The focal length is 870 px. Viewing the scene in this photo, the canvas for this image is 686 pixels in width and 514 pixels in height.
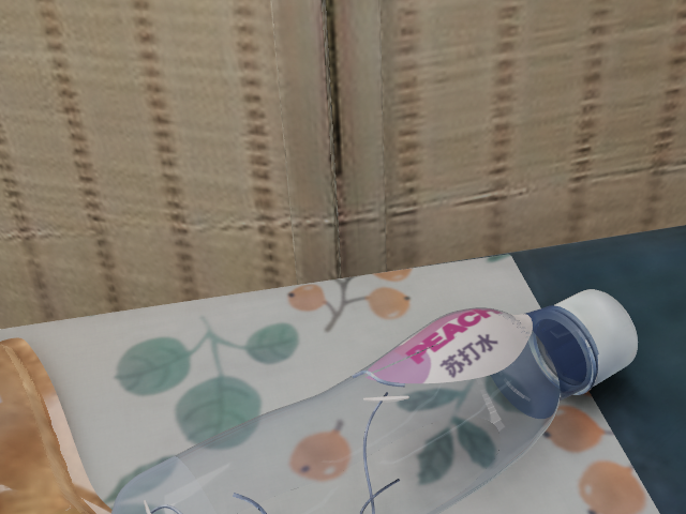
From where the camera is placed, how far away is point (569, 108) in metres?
0.552

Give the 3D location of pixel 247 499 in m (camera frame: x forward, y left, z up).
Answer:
(0.232, 0.026, -0.065)

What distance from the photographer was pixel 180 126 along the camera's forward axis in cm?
53.7

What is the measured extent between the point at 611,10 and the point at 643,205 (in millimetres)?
155

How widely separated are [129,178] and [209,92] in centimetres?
9.6

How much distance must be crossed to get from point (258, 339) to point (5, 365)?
0.097 m

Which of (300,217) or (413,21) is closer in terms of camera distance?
(413,21)

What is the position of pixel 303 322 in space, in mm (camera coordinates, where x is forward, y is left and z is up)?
(361, 16, -27)

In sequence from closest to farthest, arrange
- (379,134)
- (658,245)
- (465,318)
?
(465,318)
(658,245)
(379,134)

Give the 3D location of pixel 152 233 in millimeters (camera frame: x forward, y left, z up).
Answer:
(594, 130, 16)

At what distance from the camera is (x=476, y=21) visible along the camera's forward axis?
0.499 metres

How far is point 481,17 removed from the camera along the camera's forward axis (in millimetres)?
498

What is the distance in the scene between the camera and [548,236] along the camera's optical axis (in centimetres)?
60.3

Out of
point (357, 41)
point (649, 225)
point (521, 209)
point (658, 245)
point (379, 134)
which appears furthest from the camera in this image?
point (649, 225)

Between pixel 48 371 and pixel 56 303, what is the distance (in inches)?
13.44

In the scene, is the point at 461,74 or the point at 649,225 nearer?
the point at 461,74

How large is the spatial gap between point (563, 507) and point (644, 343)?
0.093m

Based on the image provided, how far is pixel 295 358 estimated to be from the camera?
34.3 cm

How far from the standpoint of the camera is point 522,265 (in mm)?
389

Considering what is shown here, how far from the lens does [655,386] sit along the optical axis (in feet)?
1.066

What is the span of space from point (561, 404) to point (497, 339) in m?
0.061

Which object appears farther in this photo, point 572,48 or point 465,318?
point 572,48

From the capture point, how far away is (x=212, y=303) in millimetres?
374
